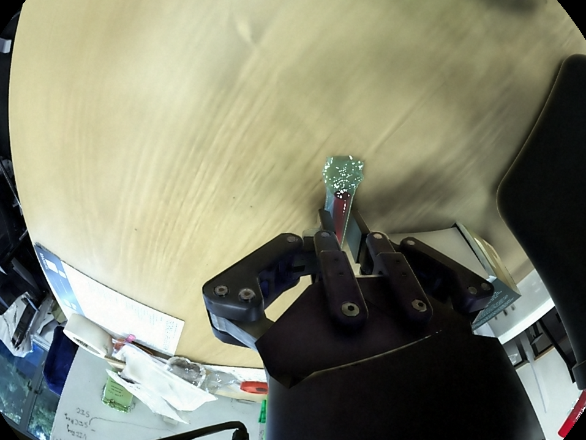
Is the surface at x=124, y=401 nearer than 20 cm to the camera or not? No.
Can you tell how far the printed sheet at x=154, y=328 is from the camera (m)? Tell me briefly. The depth of the printed sheet at x=154, y=328 is 0.313 m.
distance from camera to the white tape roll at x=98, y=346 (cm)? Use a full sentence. Measured from the camera, the white tape roll at x=98, y=346 is 33.9 cm away.
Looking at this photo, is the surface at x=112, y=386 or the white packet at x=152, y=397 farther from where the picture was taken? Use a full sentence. For the surface at x=112, y=386 versus the white packet at x=152, y=397, the deeper object is the surface at x=112, y=386.
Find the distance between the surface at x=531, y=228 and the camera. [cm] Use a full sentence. Relative to the camera, the surface at x=531, y=228 sits at a depth of 10.1 cm.
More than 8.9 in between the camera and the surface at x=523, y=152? No.
